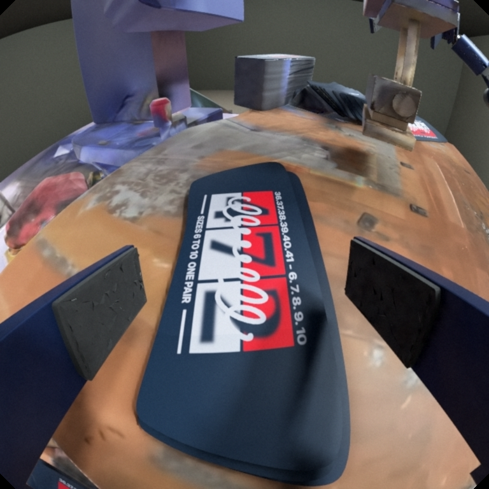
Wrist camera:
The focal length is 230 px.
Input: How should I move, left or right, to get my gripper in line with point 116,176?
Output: left
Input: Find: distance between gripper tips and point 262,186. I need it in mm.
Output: 103 mm
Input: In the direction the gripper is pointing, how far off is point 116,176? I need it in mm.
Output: 146 mm
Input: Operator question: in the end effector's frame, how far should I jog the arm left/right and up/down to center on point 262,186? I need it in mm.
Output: right: 15 mm / up: 33 mm
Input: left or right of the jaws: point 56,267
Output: left
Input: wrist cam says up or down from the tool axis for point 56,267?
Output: down
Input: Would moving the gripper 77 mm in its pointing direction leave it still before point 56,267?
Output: no
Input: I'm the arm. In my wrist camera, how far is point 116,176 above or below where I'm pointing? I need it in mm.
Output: up: 50 mm
